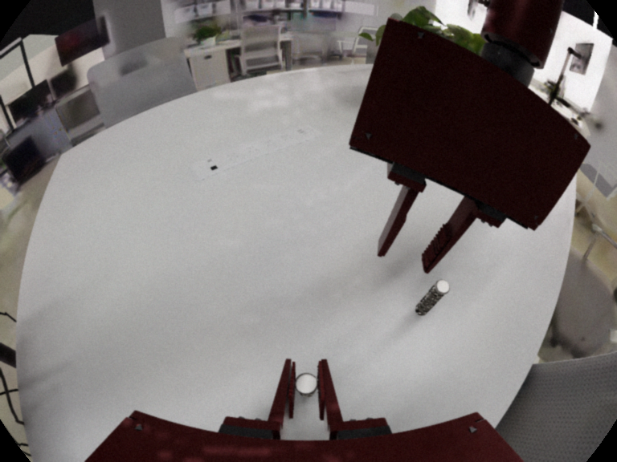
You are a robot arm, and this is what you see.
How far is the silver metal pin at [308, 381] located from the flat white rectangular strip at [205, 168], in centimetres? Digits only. 42.1
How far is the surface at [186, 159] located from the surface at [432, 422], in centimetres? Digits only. 60.0
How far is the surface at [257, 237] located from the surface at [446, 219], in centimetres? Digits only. 29.7
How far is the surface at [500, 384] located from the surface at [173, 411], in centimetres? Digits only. 36.4
